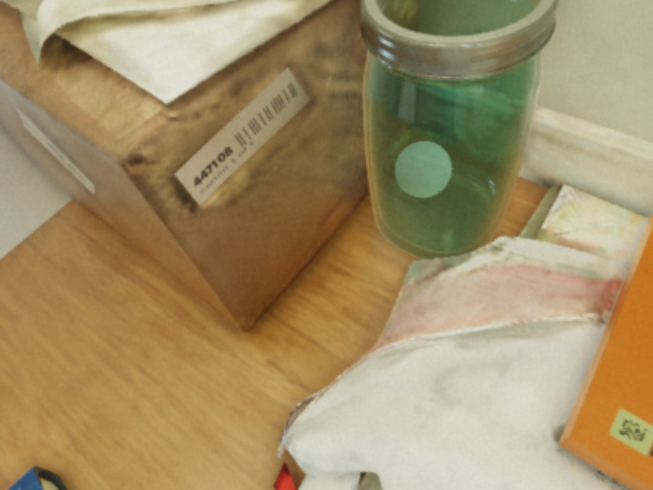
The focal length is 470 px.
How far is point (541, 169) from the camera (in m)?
0.344
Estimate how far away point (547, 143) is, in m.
0.324
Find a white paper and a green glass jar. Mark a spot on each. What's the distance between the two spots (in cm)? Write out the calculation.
White paper: at (152, 46), depth ≈ 20.5 cm
Green glass jar: at (474, 102), depth ≈ 21.3 cm
Difference in the image plane ≈ 14.4 cm
Depth difference = 21.3 − 20.5 = 0.8 cm
Distance = √(difference in the image plane² + depth difference²) = √(14.4² + 0.8²) = 14.4 cm
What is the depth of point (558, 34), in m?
0.282
